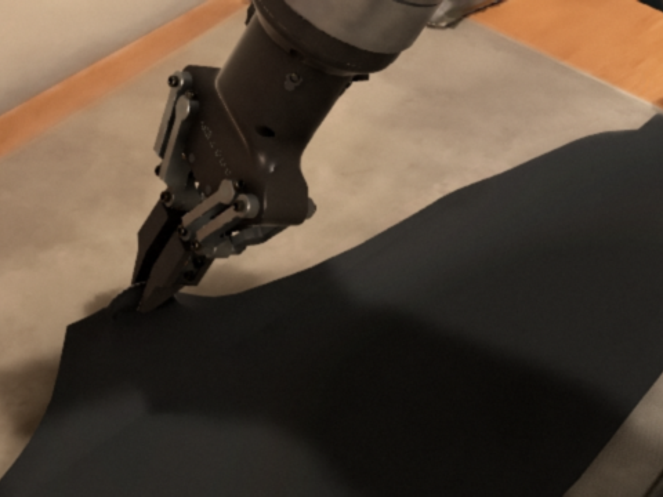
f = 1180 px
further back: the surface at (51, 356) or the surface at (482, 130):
surface at (482, 130)
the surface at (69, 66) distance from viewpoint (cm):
79
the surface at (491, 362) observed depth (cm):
63
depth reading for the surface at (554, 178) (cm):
74
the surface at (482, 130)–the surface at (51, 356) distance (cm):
33
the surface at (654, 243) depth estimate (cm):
71
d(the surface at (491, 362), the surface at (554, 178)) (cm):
16
